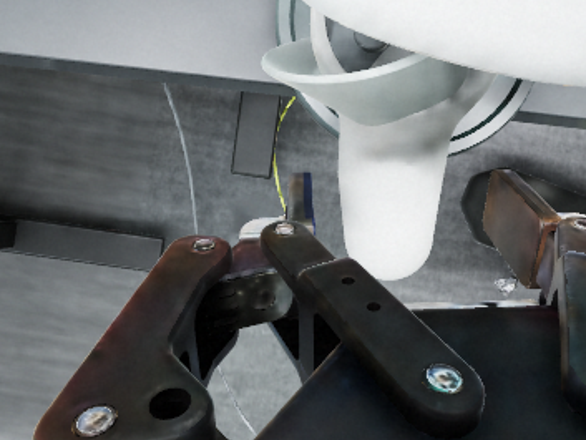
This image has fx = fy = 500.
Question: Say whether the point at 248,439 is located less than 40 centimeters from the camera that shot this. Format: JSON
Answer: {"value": false}

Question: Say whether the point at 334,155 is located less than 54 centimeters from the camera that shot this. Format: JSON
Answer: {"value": false}

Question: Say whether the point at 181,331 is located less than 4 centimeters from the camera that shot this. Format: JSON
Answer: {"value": false}

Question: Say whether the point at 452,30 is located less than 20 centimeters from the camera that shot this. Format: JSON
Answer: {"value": true}

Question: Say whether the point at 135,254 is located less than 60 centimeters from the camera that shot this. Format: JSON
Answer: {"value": false}

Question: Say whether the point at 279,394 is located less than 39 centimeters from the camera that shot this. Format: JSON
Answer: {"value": false}

